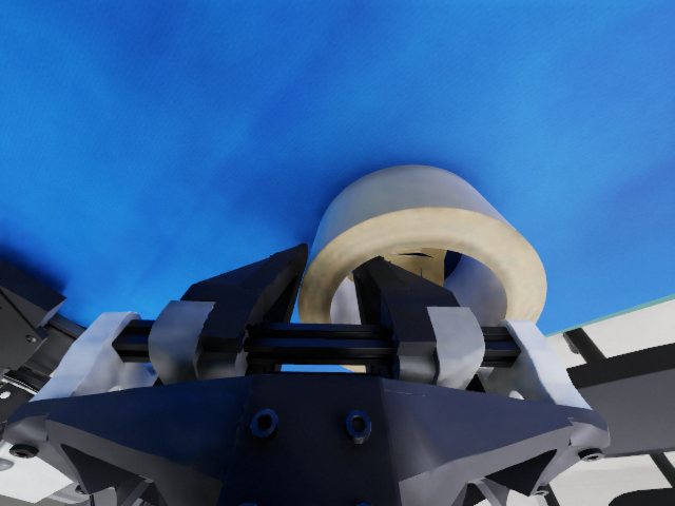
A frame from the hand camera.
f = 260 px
How far is pixel (266,368) from me, looking through this camera? Answer in meters. Roughly is fine. Digits only.
0.10
How far is pixel (525,274) from me, looking through this camera? Answer in meters. Roughly is fine. Digits only.
0.10
How far is pixel (579,98) from me, looking through this camera? Answer in meters. Roughly is fine. Digits only.
0.11
How far is pixel (148,179) from me, looking through this camera? Answer in meters. Roughly is fine. Digits only.
0.15
How far is pixel (349,317) from me, looking through this camera? Answer in meters. Roughly is fine. Digits only.
0.15
How far is pixel (509,59) from me, looking through this camera? Answer in meters. Roughly is fine. Digits only.
0.11
Need depth of pixel (488,176) from the camera. Answer in meters. Roughly is fine. Digits only.
0.13
